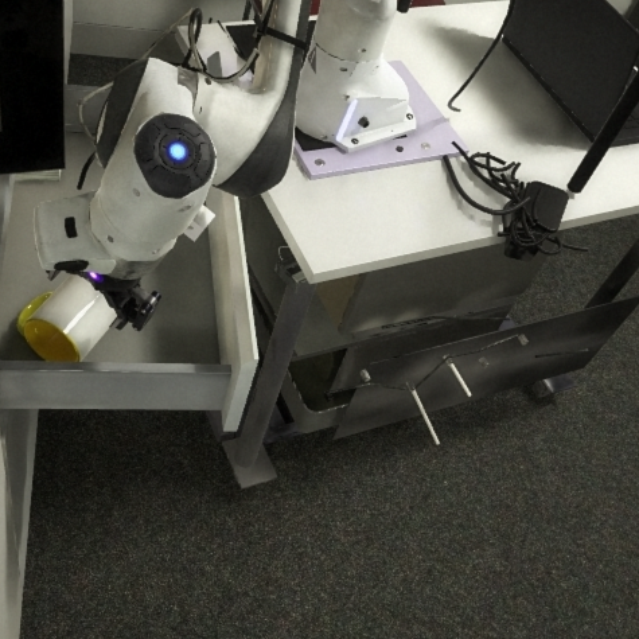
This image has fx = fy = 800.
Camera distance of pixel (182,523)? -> 5.3 feet.
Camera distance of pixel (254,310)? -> 5.7 feet.
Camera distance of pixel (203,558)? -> 5.2 feet.
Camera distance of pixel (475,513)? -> 6.0 feet.
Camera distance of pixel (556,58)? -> 4.8 feet.
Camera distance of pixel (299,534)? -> 5.5 feet.
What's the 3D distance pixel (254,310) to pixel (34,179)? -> 2.2 feet.
